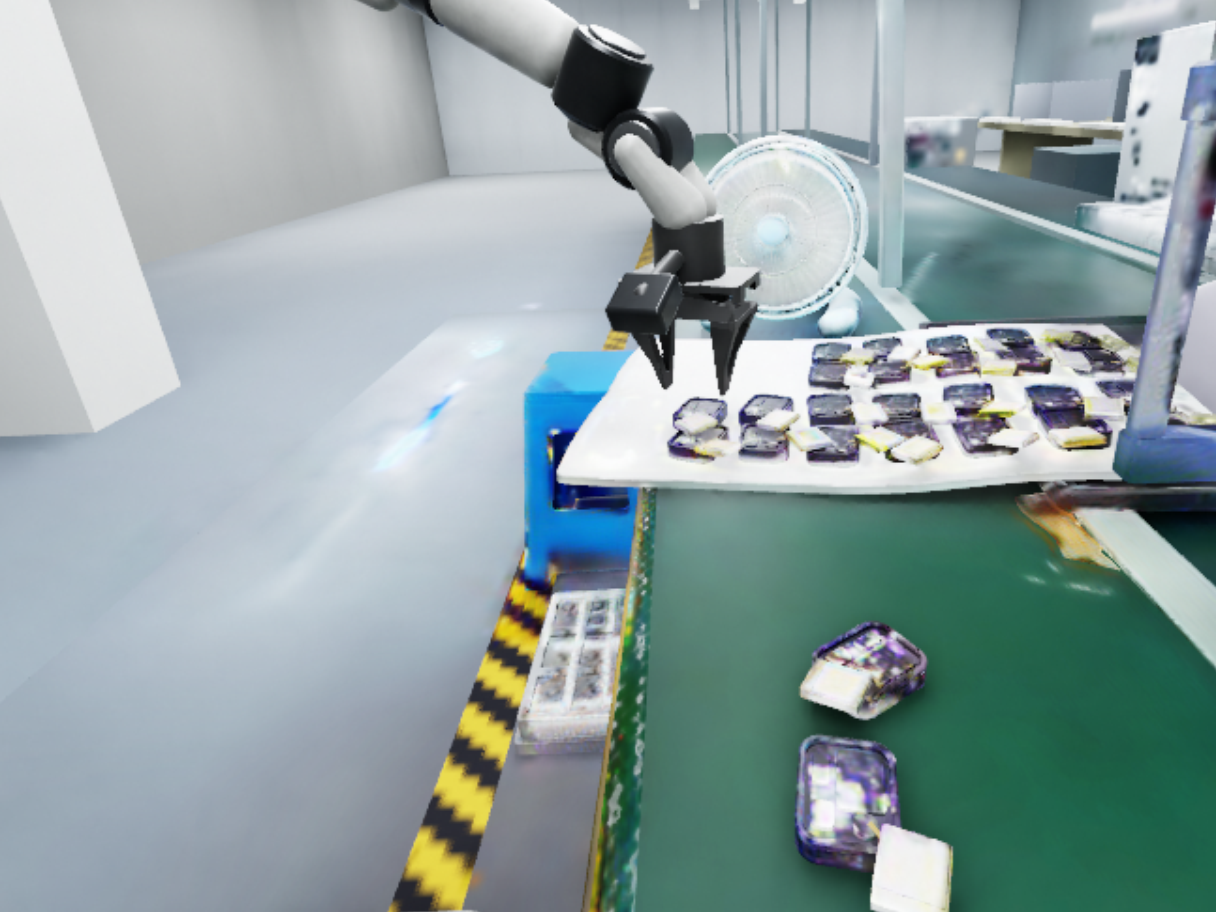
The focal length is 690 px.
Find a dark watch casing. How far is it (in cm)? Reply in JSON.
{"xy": [694, 422], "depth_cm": 57.0}
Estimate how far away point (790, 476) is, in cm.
51.8
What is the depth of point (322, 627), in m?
1.495
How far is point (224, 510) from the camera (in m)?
1.968
